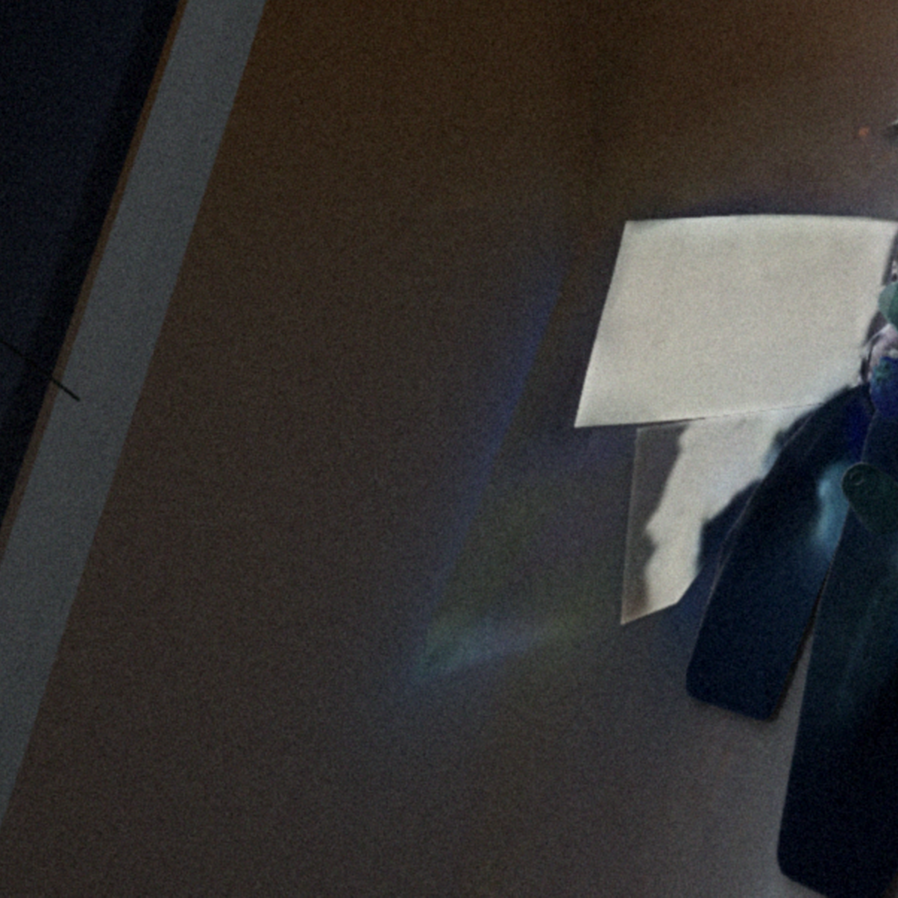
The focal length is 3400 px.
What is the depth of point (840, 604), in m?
4.218
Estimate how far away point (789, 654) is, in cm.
425.8
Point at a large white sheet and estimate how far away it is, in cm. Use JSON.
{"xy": [703, 314], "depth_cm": 457.3}
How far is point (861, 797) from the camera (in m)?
4.083
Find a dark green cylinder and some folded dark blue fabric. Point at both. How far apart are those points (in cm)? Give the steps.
Dark green cylinder: pixel (882, 507), depth ≈ 418.9 cm
Folded dark blue fabric: pixel (749, 572), depth ≈ 428.0 cm
Offset in the image plane ≈ 18.4 cm
Depth offset = 428.0 − 418.9 = 9.1 cm
Distance = √(offset in the image plane² + depth offset²) = √(18.4² + 9.1²) = 20.5 cm
